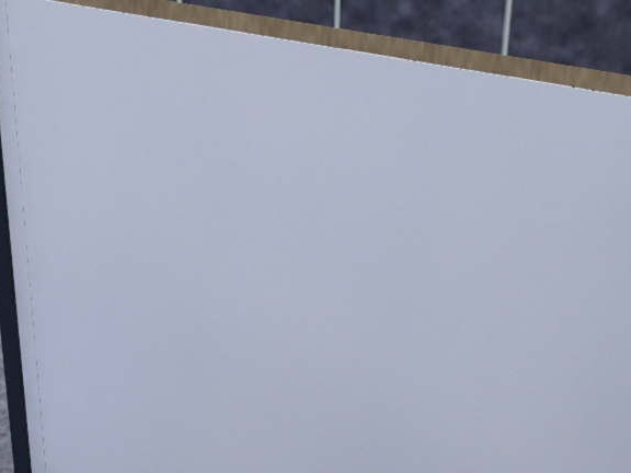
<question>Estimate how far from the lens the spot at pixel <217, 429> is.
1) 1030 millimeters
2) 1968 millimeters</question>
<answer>1) 1030 millimeters</answer>
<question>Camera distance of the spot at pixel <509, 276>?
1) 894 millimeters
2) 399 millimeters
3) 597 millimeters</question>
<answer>1) 894 millimeters</answer>
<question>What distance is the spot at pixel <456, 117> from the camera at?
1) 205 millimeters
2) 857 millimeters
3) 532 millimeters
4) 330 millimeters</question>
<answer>2) 857 millimeters</answer>
